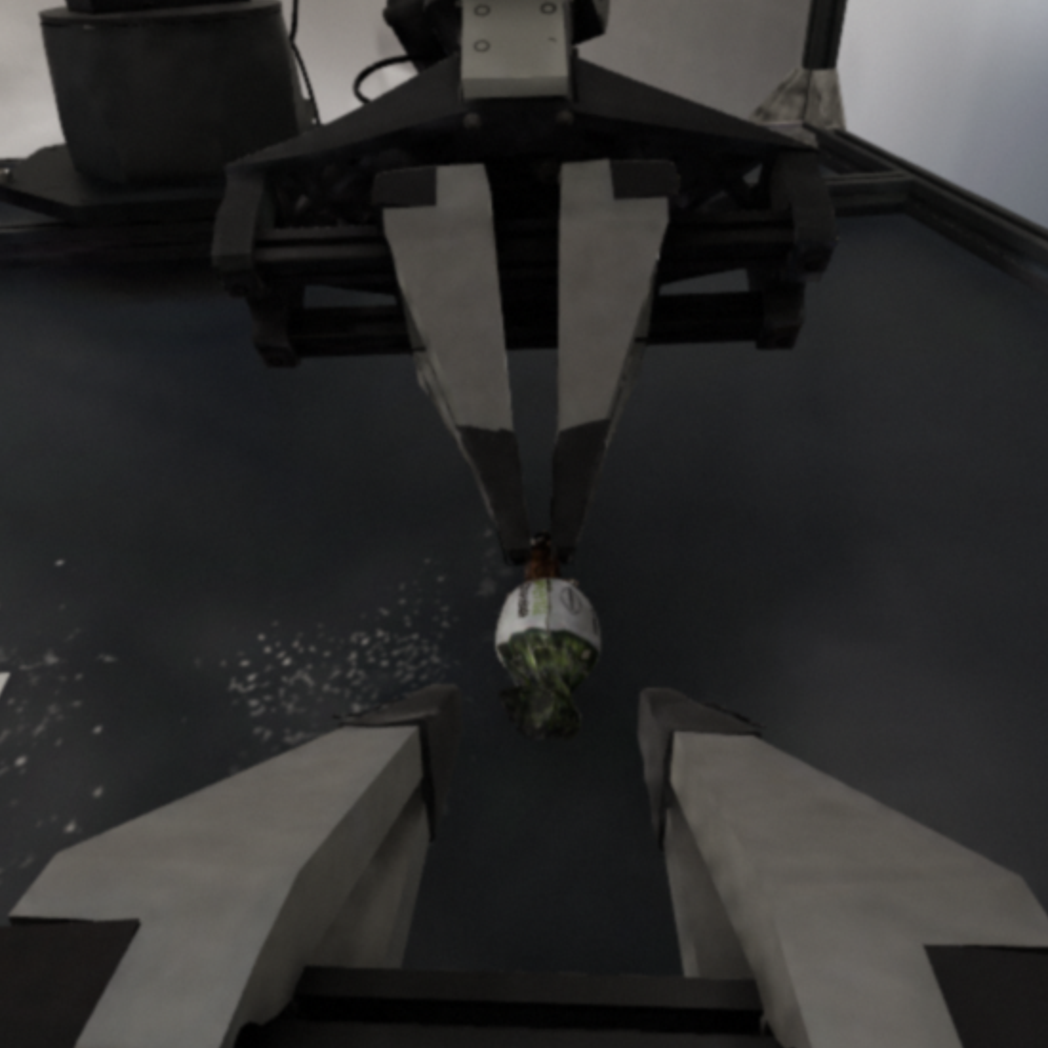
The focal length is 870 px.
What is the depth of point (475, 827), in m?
0.184
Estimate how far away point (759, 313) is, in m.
0.234
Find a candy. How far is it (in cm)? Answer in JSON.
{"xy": [536, 705], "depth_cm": 16.4}
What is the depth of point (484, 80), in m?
0.199
